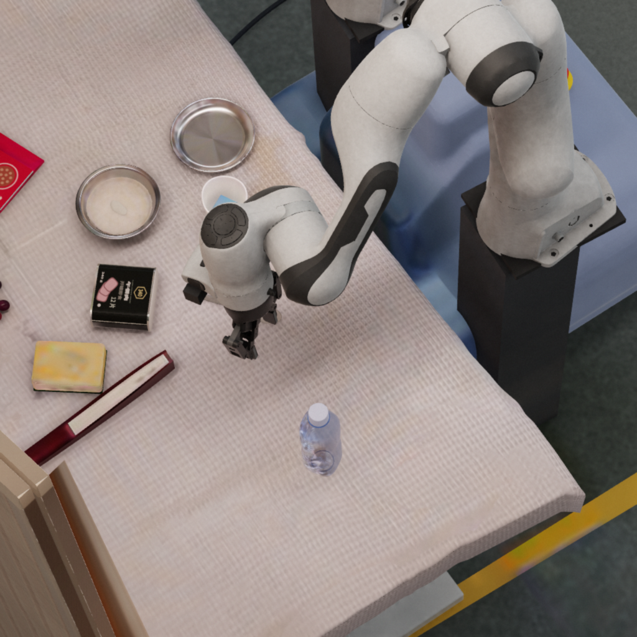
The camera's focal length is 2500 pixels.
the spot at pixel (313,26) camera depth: 4.31 m
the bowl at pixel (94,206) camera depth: 3.98 m
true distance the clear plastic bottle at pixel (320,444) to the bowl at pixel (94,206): 0.60 m
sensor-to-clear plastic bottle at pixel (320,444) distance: 3.67 m
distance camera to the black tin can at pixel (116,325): 3.89 m
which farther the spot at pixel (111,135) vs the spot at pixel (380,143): The spot at pixel (111,135)
